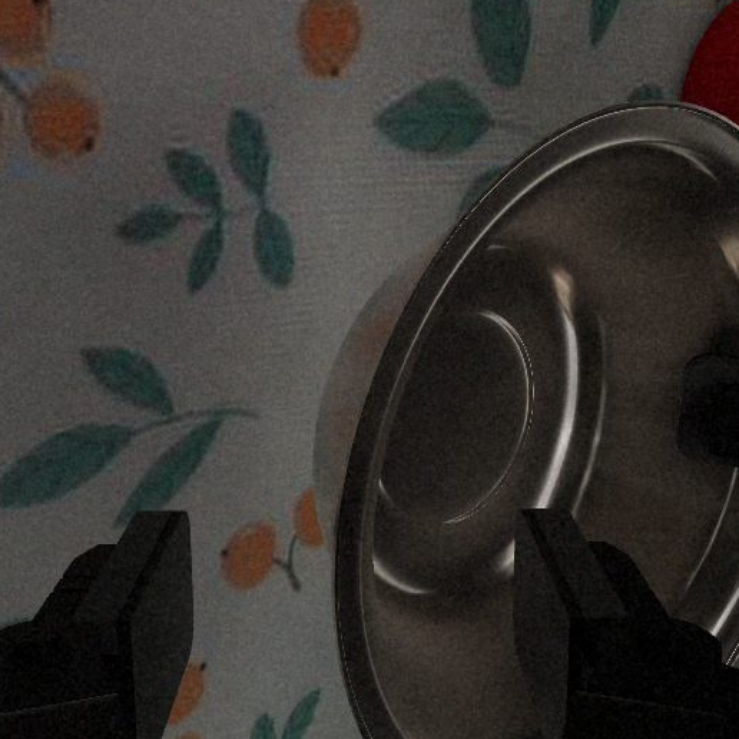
Could you estimate how far the surface at (x=80, y=695) is from the camera? I need it in millimetres. Roughly 100 mm from the viewpoint.
Could you estimate how far the surface at (x=686, y=448) is from the camera? I need it in millimetres. Roughly 225 mm from the viewpoint.
Could you estimate how far the surface at (x=593, y=165) is from the camera? I need it in millimetres. Roughly 170 mm from the viewpoint.
